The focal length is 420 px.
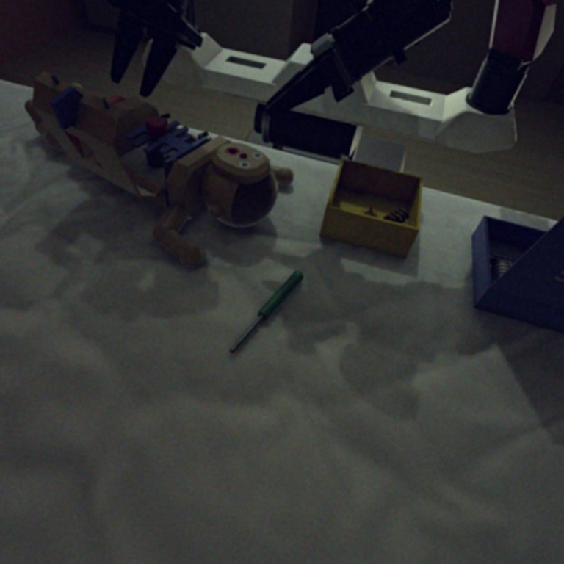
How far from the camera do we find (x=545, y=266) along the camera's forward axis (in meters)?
0.45

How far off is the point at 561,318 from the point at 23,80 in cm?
238.2

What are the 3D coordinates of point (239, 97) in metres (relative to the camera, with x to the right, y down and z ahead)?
(-0.095, -0.410, 0.921)

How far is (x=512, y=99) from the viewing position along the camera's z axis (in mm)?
788

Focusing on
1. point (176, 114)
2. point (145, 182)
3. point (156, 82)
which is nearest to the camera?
point (156, 82)

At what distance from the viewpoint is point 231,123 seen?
1924 millimetres

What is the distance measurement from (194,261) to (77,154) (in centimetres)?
20.5

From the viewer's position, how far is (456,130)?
83.0 cm

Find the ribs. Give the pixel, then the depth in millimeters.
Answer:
[161, 130], 583 millimeters

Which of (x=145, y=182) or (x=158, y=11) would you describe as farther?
(x=145, y=182)

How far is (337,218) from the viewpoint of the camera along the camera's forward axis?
57.3 cm

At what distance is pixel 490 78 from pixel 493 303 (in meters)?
0.48

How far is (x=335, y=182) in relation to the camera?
1.975 ft

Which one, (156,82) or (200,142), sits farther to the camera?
(200,142)

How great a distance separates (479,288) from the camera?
0.55m

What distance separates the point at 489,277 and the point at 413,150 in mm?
1574

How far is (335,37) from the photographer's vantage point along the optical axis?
433 mm

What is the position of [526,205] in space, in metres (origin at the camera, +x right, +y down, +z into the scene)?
(1.028, -0.322, 1.743)

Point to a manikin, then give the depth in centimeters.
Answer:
[81, 111], 45.5 centimeters
